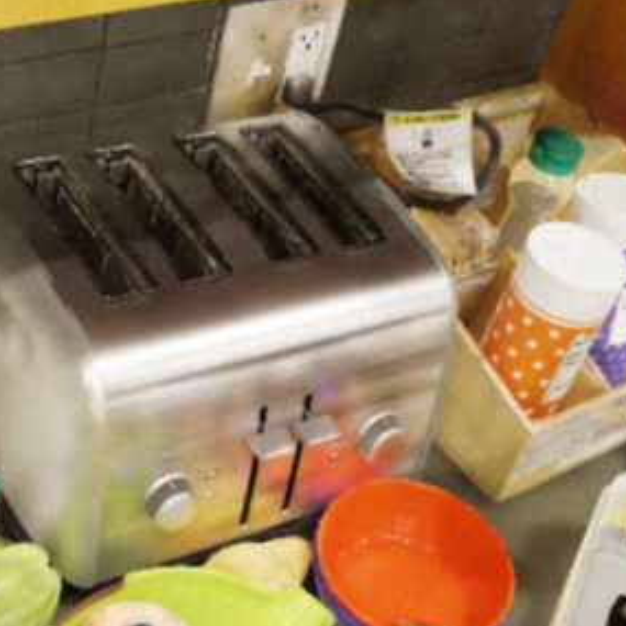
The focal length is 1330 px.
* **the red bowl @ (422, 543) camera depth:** 96.7 cm
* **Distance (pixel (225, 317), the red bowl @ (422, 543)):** 26.3 cm
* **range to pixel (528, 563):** 99.9 cm
